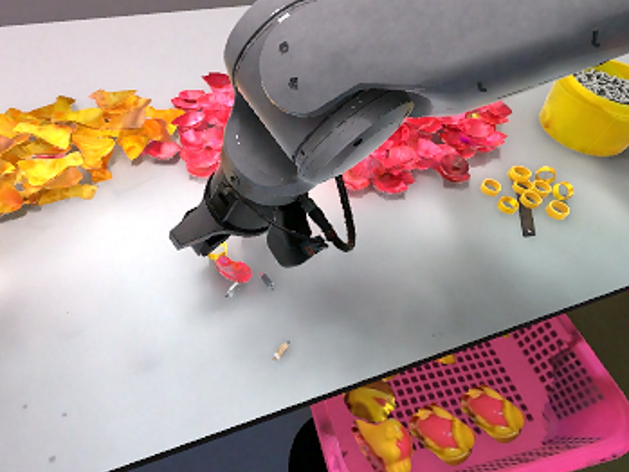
How far from the camera would you say the surface at (566, 354) is?
[A] 101.8cm [B] 61.9cm
B
How far off is the surface at (428, 164) from whoever took this picture?
[A] 65.5cm [B] 282.8cm [C] 587.6cm [D] 136.1cm
A
Which sits in front relative to the camera, the surface at (601, 368) or the surface at (592, 22)?
[A] the surface at (601, 368) [B] the surface at (592, 22)
B
What's the camera's distance to the surface at (433, 462)?
[A] 35.3cm [B] 56.7cm [C] 91.2cm
B
